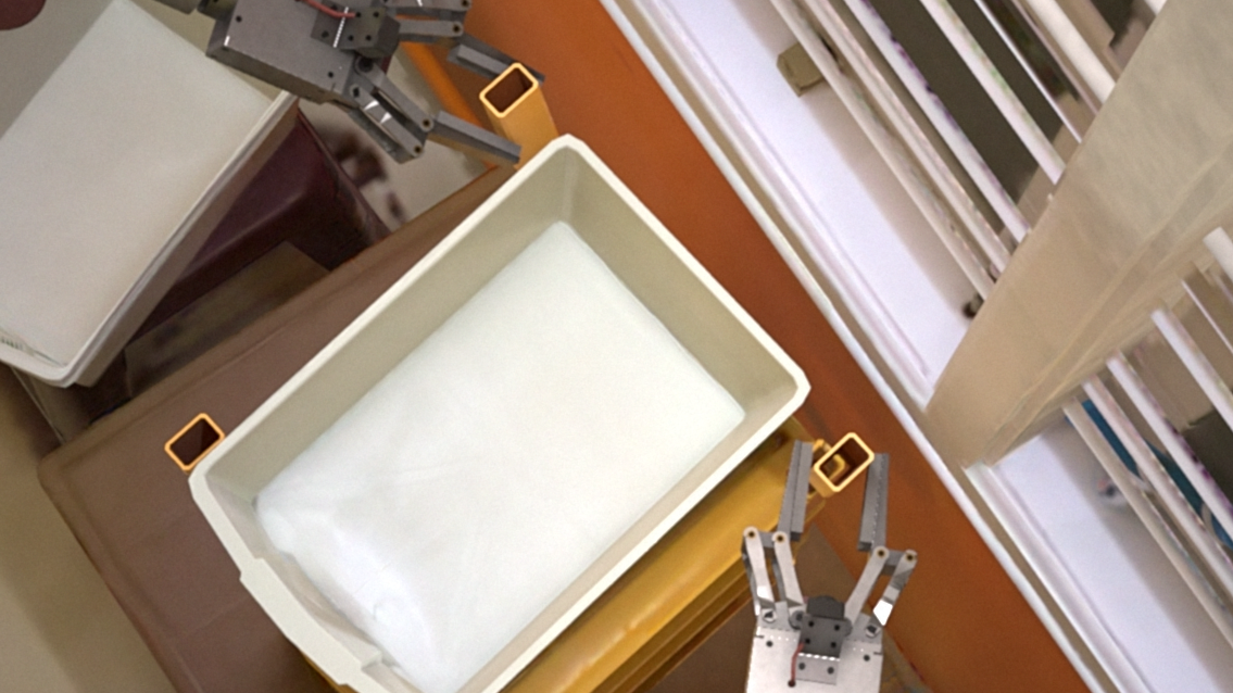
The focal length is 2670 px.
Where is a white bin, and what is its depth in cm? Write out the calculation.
Pixel: (427, 508)
Endpoints: (286, 636), (689, 254)
Size in pixels = sqrt((689 - 286)**2 + (636 - 254)**2) = 555 px
True size ~ 35.7 cm
Depth = focal length * true size / size in pixels = 2670 * 35.7 / 555 = 171.7 cm
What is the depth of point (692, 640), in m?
2.252
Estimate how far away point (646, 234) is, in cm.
173.3
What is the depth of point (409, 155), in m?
1.709
